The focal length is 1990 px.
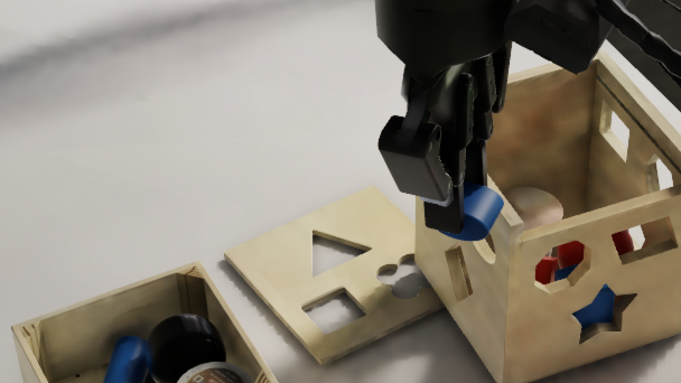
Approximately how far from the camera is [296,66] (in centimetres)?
158.2

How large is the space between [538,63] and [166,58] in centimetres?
29.8

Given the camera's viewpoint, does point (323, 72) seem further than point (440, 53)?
Yes

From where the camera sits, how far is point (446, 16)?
39.47 inches

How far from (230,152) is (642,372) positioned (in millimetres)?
374

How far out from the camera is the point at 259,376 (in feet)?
4.059

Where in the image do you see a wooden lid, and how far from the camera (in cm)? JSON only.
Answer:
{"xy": [287, 272], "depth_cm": 139.1}

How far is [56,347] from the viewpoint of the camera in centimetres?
130.6

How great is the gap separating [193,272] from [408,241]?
0.175m

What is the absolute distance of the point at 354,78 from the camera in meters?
1.566

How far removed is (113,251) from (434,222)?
37.8 cm

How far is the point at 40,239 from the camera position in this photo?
144.1 centimetres

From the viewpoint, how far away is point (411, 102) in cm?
103.8

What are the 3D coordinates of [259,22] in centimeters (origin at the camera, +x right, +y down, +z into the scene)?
(-6.7, -13.8, 163.0)

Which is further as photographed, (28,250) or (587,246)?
(28,250)

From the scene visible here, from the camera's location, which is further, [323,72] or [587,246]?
[323,72]

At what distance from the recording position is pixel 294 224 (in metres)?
1.429

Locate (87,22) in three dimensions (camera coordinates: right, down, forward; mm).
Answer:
(-209, -139, 1643)

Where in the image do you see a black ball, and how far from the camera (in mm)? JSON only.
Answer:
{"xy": [185, 352], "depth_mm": 1271}
